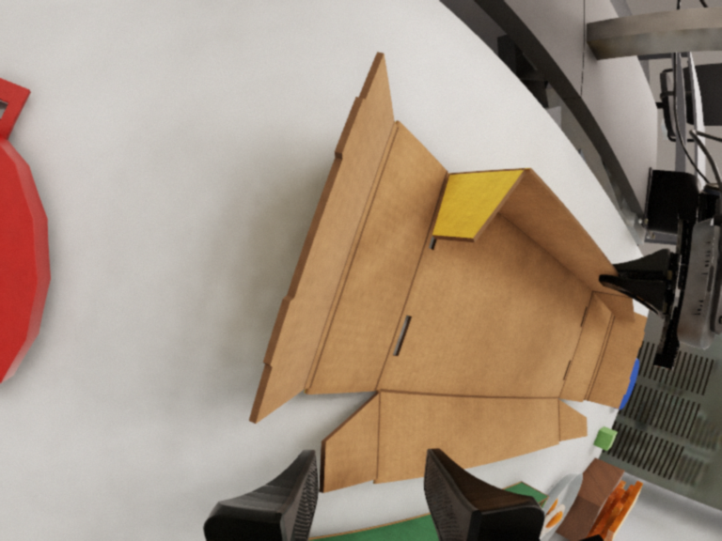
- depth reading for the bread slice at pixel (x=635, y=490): 47.5 cm
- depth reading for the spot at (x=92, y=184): 11.4 cm
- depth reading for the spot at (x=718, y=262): 16.1 cm
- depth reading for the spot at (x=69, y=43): 9.4 cm
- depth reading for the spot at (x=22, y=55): 8.3 cm
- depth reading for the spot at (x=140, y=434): 13.7 cm
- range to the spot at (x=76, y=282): 11.5 cm
